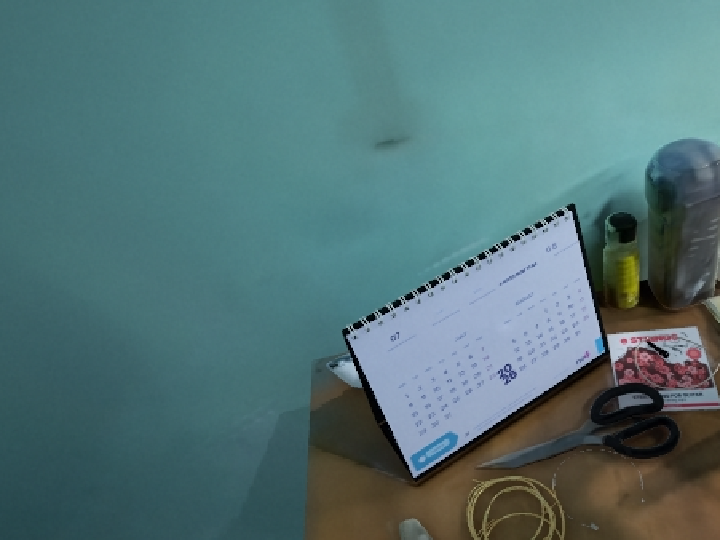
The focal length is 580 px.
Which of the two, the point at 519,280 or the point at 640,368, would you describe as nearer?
the point at 519,280

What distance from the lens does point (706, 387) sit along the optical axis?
21.46 inches

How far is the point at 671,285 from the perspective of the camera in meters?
0.607

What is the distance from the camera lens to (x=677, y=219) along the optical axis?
55.0 centimetres

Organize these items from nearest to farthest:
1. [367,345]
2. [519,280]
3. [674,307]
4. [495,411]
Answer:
1. [367,345]
2. [519,280]
3. [495,411]
4. [674,307]

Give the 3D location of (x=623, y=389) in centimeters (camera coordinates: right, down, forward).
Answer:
(26.5, 11.9, 56.1)

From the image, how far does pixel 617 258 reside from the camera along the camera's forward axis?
60.9cm

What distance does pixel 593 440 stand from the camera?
1.767ft

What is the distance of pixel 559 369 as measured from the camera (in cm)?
59.2

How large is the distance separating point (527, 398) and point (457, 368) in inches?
3.93

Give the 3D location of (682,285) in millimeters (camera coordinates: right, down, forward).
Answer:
(352, 17, 603)

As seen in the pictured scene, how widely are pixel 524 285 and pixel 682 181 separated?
178 millimetres

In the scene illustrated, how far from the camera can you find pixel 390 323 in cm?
50.6

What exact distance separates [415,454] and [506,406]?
105mm

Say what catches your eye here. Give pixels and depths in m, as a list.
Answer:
- desk calendar (449,389): 0.549 m
- black scissors (594,436): 0.540 m
- string package (693,377): 0.557 m
- large translucent bottle (677,237): 0.565 m

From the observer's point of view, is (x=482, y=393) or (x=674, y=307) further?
(x=674, y=307)

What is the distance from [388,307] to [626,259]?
28.7 centimetres

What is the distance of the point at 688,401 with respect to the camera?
0.540 metres
